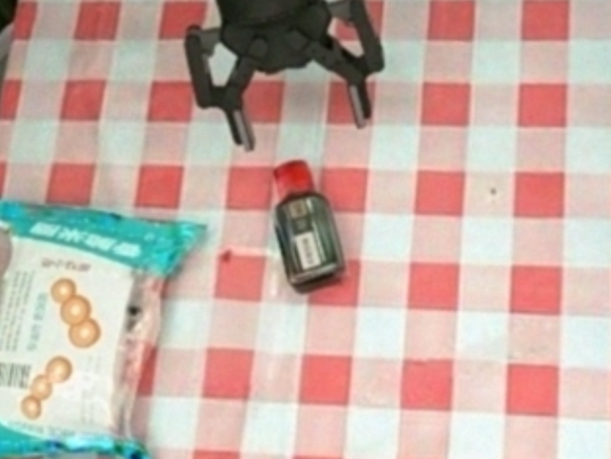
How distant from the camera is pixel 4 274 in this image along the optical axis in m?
1.259

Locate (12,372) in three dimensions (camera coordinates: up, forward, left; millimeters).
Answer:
(-114, 1214, 235)

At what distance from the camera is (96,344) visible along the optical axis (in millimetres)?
1213

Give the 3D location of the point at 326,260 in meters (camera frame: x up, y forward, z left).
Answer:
(-0.025, 1.208, -0.017)

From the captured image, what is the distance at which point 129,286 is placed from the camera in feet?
4.041

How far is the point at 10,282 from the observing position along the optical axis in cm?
124.7

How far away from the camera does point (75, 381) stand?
1.205m

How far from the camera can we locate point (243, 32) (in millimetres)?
1094

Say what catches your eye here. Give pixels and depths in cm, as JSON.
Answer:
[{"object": "black bottle", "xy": [295, 239], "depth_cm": 122.0}]

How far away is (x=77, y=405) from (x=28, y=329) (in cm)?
7.6

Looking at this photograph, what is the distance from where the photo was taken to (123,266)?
1.241m

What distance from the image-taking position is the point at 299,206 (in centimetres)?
123.0
